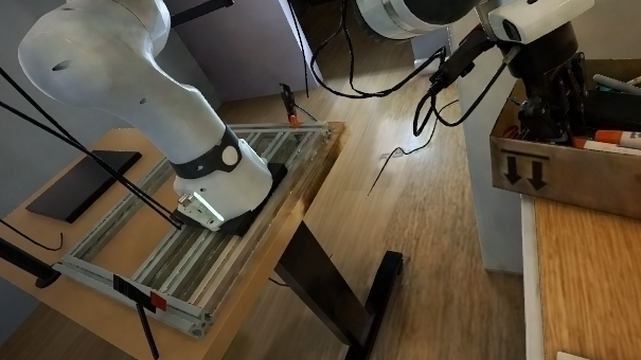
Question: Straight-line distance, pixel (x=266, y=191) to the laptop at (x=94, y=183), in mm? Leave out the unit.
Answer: 740

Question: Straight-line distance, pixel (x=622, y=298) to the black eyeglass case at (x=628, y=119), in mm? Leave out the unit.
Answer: 227

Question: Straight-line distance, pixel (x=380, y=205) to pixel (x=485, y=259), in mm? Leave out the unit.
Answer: 554

